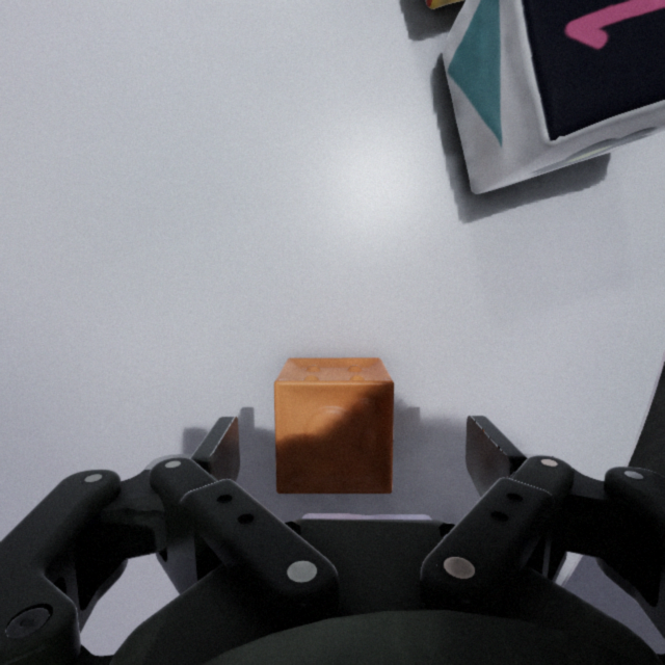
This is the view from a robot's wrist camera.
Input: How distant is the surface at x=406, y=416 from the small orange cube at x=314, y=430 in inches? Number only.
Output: 2.9
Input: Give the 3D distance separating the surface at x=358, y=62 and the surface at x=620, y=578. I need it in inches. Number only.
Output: 9.3
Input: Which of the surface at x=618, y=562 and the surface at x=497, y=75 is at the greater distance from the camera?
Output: surface at x=497, y=75
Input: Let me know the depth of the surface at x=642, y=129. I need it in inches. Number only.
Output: 6.2
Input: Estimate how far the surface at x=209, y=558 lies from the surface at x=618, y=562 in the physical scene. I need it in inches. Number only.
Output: 3.9
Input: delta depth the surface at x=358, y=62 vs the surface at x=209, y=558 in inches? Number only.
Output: 4.9
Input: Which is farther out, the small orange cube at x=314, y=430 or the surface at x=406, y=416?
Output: surface at x=406, y=416
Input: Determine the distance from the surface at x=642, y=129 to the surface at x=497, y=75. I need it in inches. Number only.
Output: 2.3
